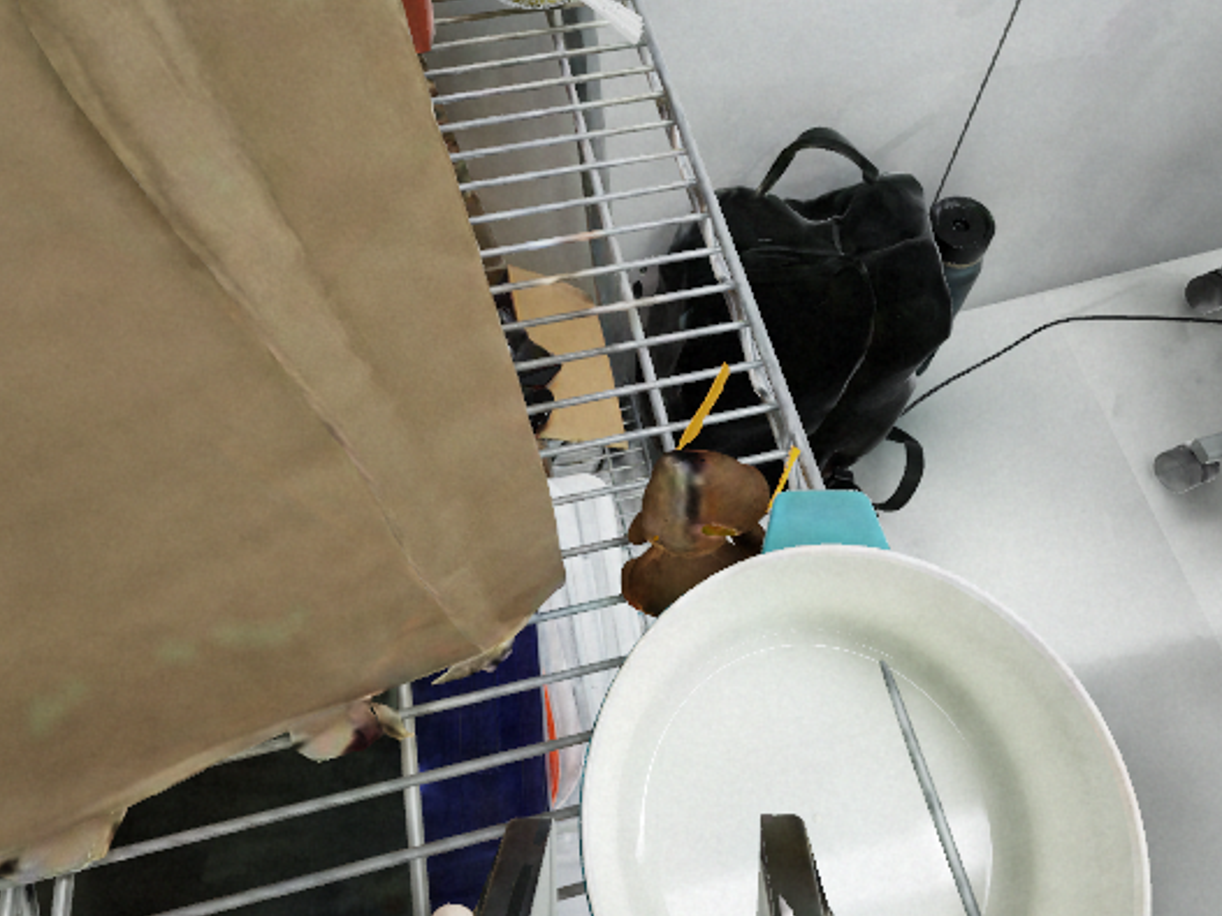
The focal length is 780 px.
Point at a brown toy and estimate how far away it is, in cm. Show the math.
Position in the image: (706, 515)
Opposite edges: (651, 475), (762, 519)
Size in the image = sqrt((762 - 651)^2 + (519 - 475)^2) = 119 px
Actual size ≈ 3.8 cm
Distance from the camera = focal length * actual size / size in the image = 780 * 3.8 / 119 = 24.9 cm
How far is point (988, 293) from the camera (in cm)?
120.7
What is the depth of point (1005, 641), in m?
0.201
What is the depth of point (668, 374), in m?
0.876
